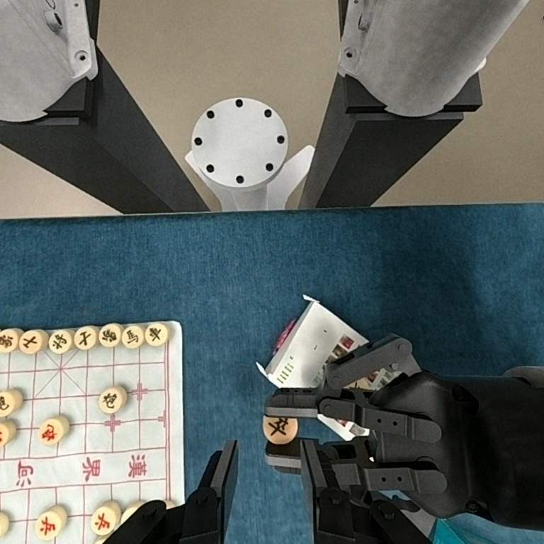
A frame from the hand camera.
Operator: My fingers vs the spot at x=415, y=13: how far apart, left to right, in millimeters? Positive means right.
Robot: +136
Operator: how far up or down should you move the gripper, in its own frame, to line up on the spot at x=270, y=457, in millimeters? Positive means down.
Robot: +14
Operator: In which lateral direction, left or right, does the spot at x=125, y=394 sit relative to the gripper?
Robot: left
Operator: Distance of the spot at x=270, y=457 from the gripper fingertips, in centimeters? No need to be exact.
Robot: 3
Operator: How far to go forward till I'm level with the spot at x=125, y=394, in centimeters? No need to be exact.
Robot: 12
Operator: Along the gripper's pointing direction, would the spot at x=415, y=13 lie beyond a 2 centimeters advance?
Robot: Yes.
